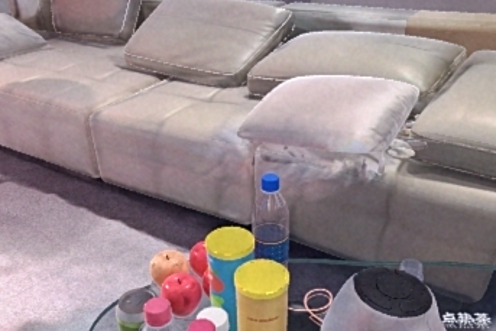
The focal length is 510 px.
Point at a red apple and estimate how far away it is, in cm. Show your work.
Pixel: (188, 285)
Opposite edges: (171, 276), (195, 312)
Size in pixels = sqrt((195 - 171)**2 + (312 - 276)**2) = 43 px
Physical size ~ 7.2 cm
Distance = focal length * physical size / size in pixels = 510 * 7.2 / 43 = 85.4 cm
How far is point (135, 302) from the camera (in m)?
0.731
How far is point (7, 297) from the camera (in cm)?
151.6
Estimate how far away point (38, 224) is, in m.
1.857
